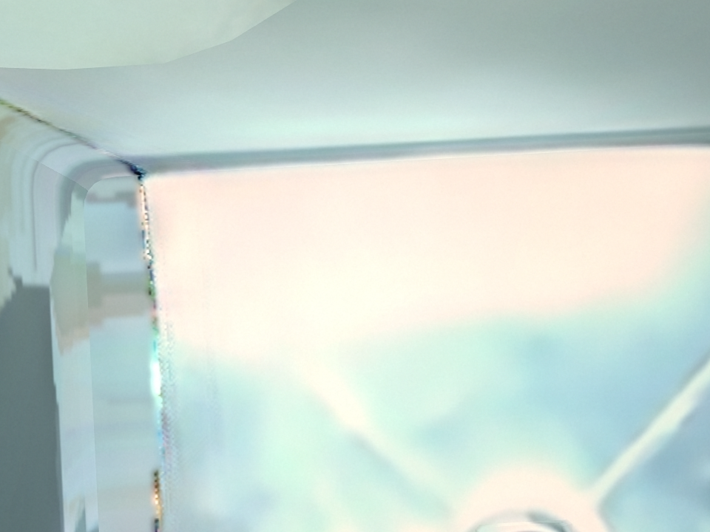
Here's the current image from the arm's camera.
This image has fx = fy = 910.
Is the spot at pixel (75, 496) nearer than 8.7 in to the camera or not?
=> No
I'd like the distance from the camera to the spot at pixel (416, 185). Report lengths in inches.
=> 18.8
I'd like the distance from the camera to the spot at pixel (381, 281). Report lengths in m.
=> 0.478
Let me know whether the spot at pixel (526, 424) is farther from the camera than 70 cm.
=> No
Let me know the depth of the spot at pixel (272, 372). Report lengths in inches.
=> 18.7
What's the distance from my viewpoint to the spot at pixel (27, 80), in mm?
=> 287
